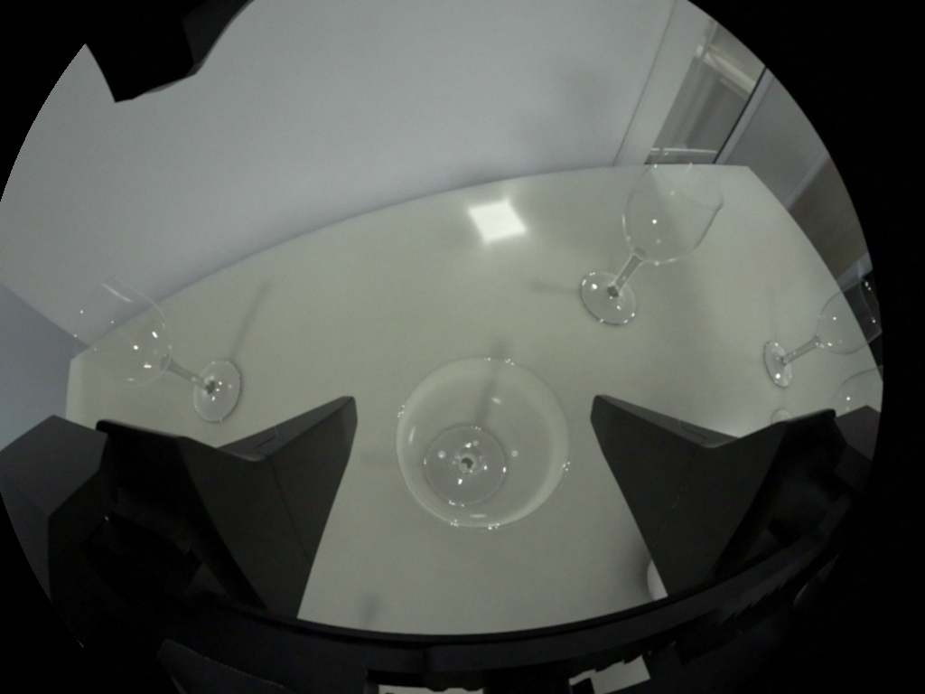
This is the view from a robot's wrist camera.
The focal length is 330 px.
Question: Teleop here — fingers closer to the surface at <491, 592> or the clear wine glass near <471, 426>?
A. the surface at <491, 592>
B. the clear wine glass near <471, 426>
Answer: B.

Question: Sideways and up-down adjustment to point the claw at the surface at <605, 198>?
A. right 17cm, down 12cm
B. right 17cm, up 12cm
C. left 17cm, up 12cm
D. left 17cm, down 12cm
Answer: B.

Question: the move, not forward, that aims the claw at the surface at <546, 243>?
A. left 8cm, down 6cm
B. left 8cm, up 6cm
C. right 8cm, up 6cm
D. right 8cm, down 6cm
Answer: C.

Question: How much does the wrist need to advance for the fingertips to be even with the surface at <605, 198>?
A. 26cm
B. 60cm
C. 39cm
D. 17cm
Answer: A.

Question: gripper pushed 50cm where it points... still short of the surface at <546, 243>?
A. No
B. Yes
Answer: A.

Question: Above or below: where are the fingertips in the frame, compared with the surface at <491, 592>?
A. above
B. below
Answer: A.

